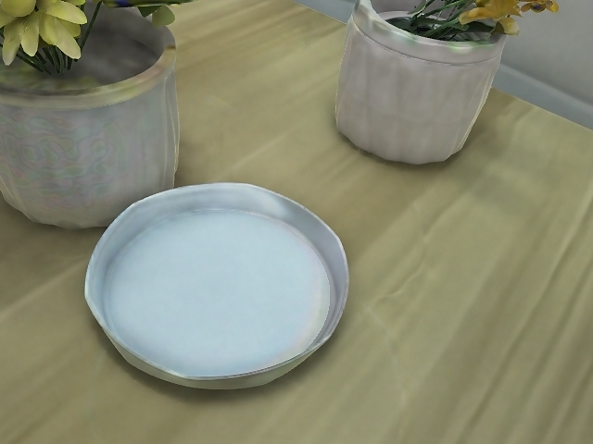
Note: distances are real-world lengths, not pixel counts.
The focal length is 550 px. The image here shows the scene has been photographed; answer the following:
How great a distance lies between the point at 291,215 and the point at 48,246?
113mm

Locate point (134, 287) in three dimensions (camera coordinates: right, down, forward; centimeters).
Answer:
(-6.9, 2.8, 24.1)

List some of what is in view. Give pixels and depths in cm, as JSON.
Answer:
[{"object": "small white saucer", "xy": [224, 326], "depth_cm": 23.1}]

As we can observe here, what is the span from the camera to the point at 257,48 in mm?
418

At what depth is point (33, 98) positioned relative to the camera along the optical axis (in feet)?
0.692

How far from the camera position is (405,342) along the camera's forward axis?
0.779ft

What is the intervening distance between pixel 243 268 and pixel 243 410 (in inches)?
2.68

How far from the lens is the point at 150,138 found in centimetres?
24.9

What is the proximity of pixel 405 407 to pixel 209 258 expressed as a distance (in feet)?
0.355

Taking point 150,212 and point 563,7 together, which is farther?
point 563,7

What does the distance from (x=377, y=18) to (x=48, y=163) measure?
176mm

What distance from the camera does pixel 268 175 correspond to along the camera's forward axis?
310 millimetres

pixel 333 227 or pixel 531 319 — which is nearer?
pixel 531 319

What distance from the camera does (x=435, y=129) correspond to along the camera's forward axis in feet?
1.015

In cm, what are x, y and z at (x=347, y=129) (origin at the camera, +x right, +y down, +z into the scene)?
(3.1, -5.6, 33.6)

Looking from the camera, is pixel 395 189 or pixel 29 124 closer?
pixel 29 124

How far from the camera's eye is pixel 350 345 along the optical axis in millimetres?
234

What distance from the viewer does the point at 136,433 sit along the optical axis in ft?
0.649
